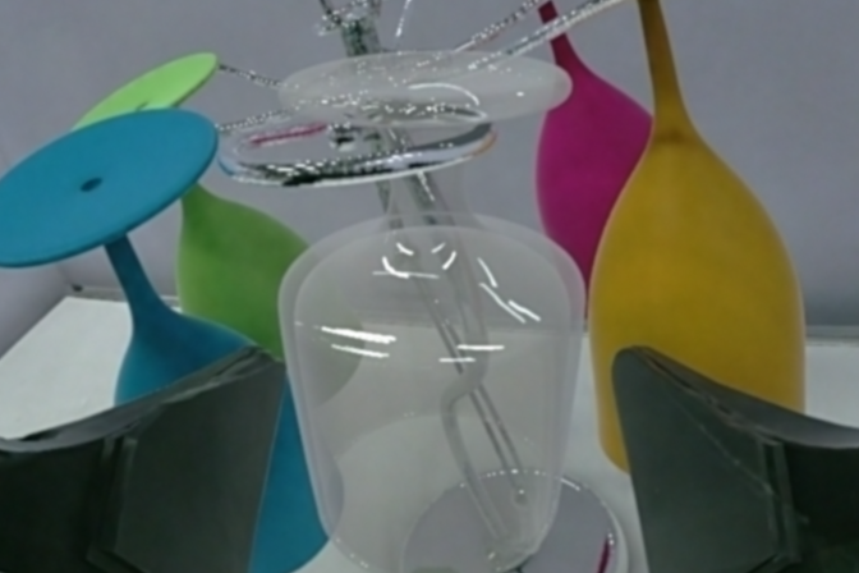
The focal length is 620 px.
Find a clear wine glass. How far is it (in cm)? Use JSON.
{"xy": [448, 454], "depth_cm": 11.6}
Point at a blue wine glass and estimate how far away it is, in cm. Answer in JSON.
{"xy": [67, 193], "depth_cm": 14.7}
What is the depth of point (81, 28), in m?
0.604
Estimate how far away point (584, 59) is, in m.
0.443
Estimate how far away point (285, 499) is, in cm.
20.6
